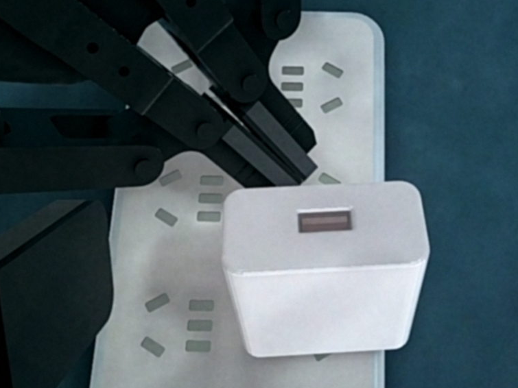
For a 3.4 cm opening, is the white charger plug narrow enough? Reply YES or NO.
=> NO
